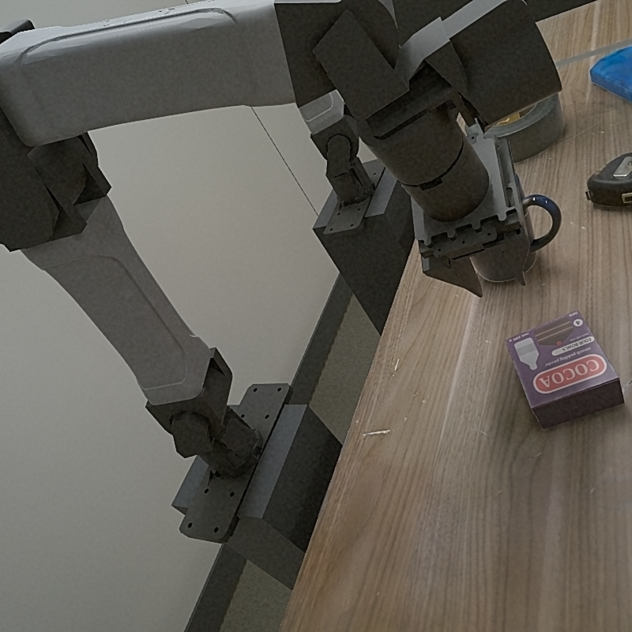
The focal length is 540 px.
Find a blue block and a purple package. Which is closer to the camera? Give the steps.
Blue block: at (630, 83), depth ≈ 74.6 cm
Purple package: at (550, 375), depth ≈ 47.7 cm
Depths: 47.7 < 74.6
Closer to the camera: purple package
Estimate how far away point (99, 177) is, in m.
0.425
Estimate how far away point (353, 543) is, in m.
0.493
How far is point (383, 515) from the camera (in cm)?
49.8
